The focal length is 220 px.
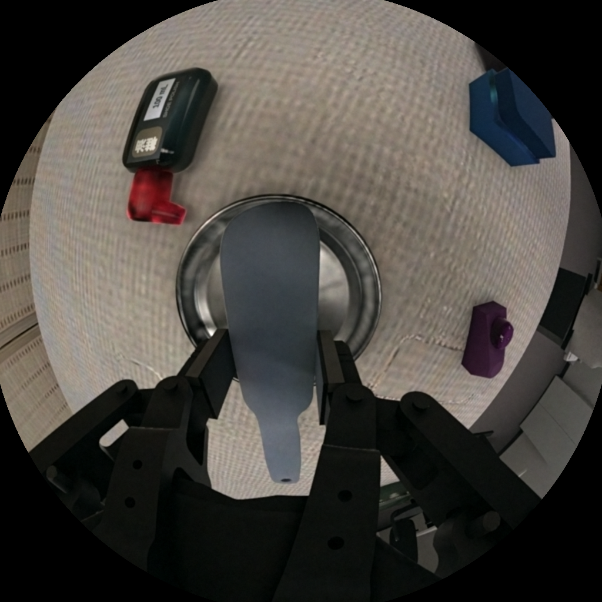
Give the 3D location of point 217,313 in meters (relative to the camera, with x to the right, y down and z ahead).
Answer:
(-0.062, 0.009, 0.152)

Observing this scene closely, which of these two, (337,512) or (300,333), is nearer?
(337,512)

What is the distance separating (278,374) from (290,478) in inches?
5.37

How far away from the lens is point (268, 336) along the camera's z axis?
0.288ft

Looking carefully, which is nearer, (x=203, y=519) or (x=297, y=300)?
(x=203, y=519)

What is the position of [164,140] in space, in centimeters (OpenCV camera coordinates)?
(-7.9, -9.3, 8.2)

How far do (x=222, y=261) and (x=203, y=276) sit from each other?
7.6 centimetres

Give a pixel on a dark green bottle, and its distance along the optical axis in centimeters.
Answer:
(164, 104), 7.2 centimeters

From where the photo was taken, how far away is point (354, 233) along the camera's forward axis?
120 mm

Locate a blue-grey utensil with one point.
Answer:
[264,270]

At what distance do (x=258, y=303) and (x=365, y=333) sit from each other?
91 mm

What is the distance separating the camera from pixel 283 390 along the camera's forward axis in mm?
99

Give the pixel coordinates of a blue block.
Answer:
[472,127]

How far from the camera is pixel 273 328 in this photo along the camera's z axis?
0.086 m

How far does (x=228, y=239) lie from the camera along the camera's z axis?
7.3cm

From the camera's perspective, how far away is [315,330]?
0.087 metres

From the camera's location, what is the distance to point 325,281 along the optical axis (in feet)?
0.472

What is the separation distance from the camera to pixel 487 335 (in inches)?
5.30

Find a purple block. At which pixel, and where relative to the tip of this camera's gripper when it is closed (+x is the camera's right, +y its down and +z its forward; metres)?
(487, 321), offset (0.171, -0.006, 0.039)

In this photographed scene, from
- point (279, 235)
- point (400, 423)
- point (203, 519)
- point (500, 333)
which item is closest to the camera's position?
point (203, 519)
